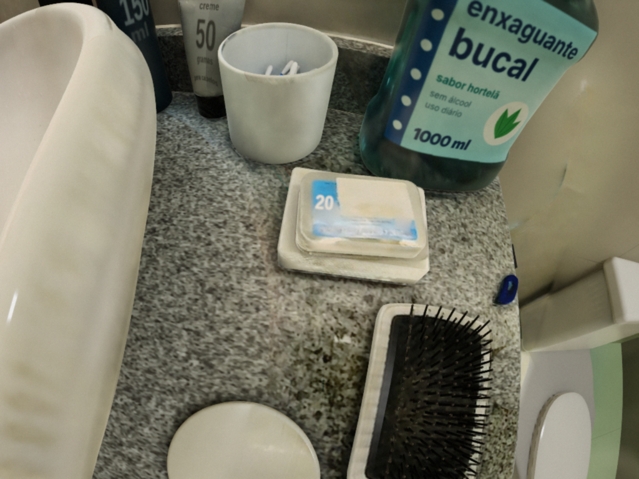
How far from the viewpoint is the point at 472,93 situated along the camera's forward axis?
160 mm

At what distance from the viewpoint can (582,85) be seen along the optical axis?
19.8cm

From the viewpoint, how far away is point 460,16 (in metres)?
0.119

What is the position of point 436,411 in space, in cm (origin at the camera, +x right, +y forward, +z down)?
(6.7, 15.1, 9.8)

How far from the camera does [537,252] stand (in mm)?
474

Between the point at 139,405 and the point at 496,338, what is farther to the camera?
the point at 496,338

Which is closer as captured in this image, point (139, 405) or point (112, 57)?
point (112, 57)

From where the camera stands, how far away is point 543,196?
1.148ft

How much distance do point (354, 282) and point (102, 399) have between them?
0.541ft

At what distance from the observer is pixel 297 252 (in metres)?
0.183

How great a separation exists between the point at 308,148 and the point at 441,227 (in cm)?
12.2

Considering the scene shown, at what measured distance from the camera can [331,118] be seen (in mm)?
274

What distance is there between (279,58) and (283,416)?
0.261 meters

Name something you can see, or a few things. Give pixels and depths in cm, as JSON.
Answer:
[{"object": "white cup", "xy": [268, 130], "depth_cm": 20.5}, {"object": "rectangular packet", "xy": [387, 221], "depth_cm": 18.1}, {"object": "white hairbrush", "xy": [419, 362], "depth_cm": 16.6}, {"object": "small dark blue teardrop", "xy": [502, 299], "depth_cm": 20.3}]

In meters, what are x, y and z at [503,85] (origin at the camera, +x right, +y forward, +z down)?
(0.112, 0.151, -0.094)

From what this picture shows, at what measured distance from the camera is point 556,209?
36.5 cm

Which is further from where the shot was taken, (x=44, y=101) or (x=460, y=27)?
(x=44, y=101)

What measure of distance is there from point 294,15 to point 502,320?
294mm
